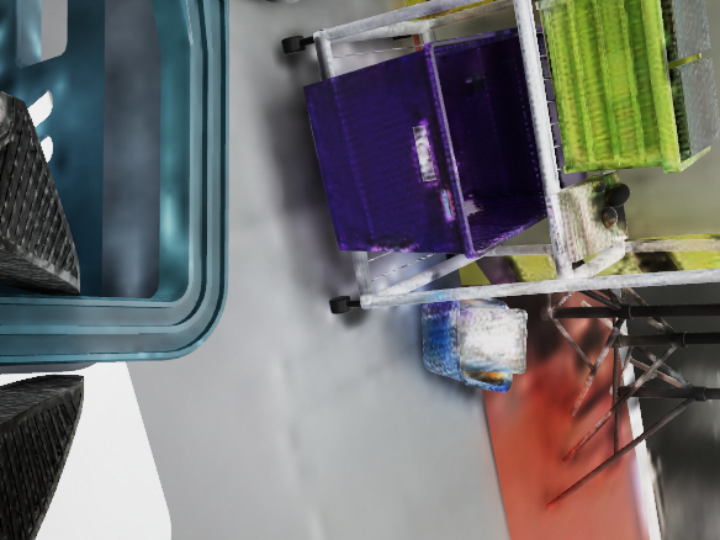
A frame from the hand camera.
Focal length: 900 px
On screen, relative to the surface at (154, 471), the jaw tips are higher.
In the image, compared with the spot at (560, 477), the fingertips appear higher.
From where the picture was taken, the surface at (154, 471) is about 50 cm away.
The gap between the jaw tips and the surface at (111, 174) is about 6 cm.
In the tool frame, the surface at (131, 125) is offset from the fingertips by 0 cm right, 5 cm up and 3 cm forward.
